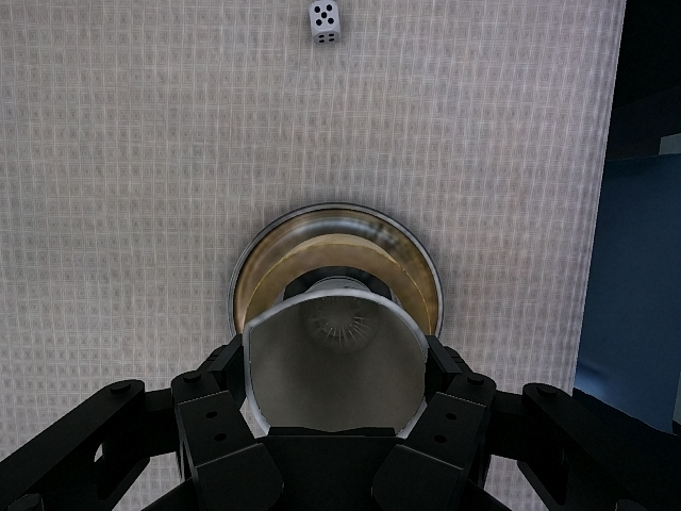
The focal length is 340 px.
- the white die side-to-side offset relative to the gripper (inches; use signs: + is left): 0.3
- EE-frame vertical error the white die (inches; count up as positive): 6.5
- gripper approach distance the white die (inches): 2.5
